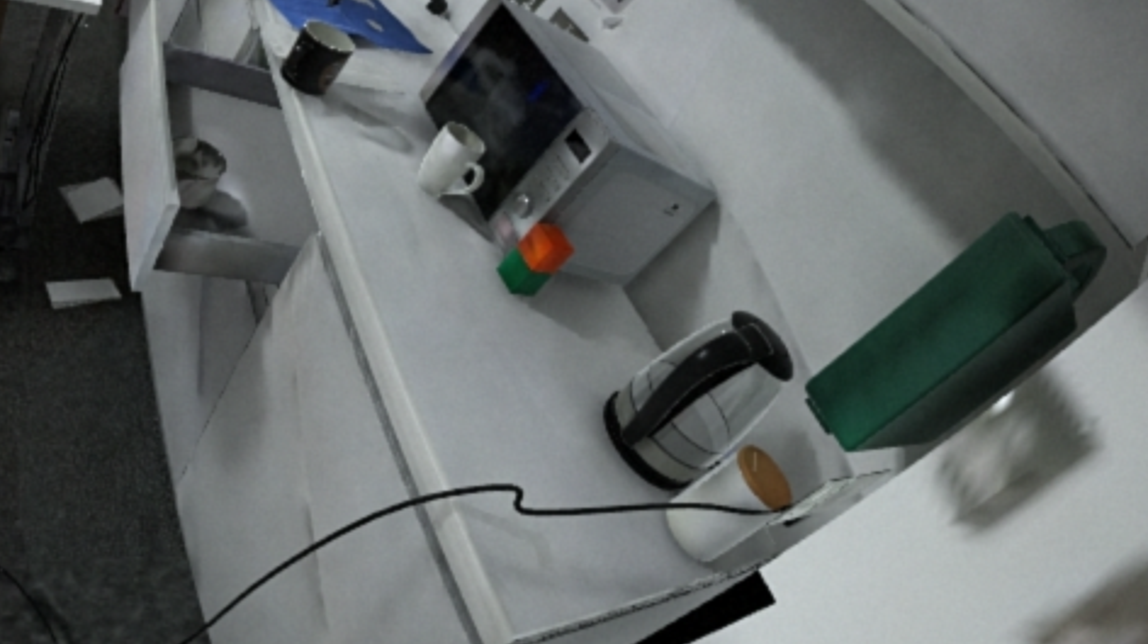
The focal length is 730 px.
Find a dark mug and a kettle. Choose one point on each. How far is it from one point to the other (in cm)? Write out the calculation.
Dark mug: at (324, 64), depth ≈ 96.4 cm
Kettle: at (696, 431), depth ≈ 89.9 cm
Difference in the image plane ≈ 75.9 cm
Depth difference = 96.4 − 89.9 = 6.5 cm
Distance = √(difference in the image plane² + depth difference²) = √(75.9² + 6.5²) = 76.2 cm
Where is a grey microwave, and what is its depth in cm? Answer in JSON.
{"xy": [558, 110], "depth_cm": 98.3}
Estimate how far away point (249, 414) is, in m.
1.038
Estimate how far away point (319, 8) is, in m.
1.217
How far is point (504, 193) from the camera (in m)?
1.051
